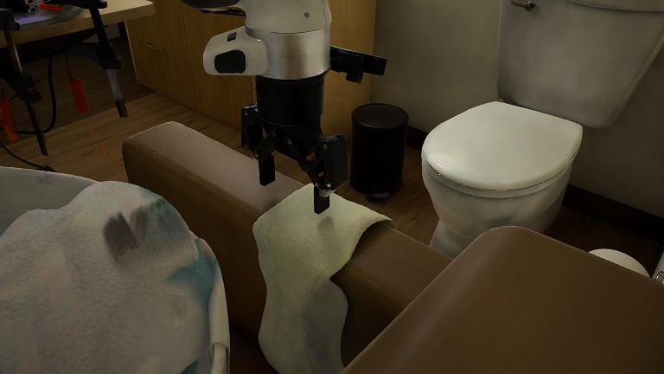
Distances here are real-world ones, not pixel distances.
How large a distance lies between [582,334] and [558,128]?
3.995 ft

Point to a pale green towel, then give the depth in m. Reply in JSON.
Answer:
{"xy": [308, 324], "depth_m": 0.585}

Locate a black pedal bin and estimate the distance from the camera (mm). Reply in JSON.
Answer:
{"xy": [386, 141], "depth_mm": 1746}

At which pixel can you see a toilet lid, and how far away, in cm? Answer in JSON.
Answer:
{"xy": [489, 155], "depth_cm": 126.9}

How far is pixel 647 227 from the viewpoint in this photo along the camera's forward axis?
65.93 inches

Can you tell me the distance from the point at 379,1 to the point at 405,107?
43.6 centimetres

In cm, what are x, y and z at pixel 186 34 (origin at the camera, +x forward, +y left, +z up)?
(224.9, 65.0, 68.1)

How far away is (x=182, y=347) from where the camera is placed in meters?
0.359

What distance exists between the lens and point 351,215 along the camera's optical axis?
0.606m

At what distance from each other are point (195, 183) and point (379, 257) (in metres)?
0.286

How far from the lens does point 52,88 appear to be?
3.274ft

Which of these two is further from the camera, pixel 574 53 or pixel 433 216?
pixel 433 216

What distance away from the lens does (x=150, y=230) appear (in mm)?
382

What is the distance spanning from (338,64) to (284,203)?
0.609 ft

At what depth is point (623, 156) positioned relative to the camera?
1.631 m

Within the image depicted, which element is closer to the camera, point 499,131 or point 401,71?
point 499,131

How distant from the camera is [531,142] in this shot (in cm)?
131.7

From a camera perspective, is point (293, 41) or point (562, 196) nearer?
point (293, 41)

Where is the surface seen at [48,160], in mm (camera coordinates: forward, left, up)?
(2063, 1159, 108)

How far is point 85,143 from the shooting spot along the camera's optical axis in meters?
2.185
